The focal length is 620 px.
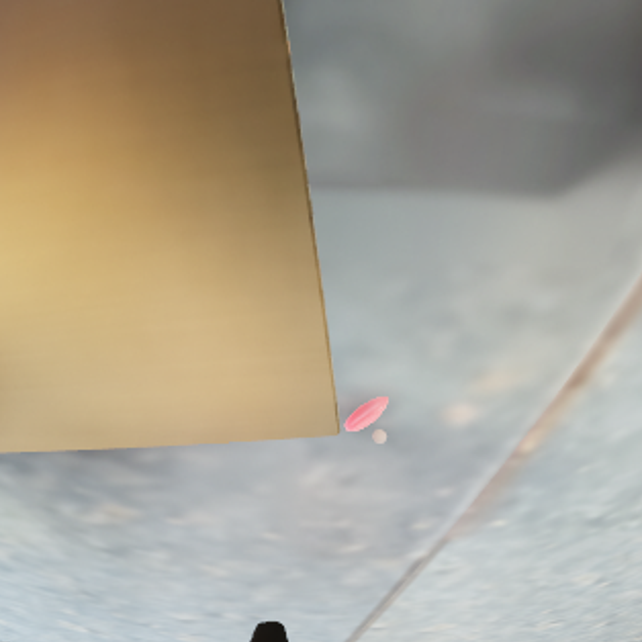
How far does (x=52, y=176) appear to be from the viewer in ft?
0.22

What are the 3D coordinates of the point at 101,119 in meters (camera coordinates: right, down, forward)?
(-0.024, -0.023, 0.063)

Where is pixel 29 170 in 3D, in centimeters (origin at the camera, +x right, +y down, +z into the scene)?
(-3.5, -1.9, 6.7)

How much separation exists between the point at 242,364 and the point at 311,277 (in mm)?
21

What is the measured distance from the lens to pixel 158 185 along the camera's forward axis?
0.07 m

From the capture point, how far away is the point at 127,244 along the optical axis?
7.6 cm

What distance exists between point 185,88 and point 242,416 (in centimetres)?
5.9

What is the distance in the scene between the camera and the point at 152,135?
2.57 inches

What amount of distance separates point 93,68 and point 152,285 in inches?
1.25

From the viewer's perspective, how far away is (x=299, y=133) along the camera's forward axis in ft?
0.22

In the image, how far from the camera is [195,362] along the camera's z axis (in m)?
0.09

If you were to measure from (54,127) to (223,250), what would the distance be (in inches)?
1.03

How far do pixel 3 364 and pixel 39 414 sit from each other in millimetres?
14

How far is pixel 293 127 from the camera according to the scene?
0.07m

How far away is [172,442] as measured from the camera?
0.11 meters

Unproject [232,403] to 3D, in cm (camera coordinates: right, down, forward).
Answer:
(-1.5, 1.4, 10.1)

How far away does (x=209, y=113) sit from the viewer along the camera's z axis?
0.06 m
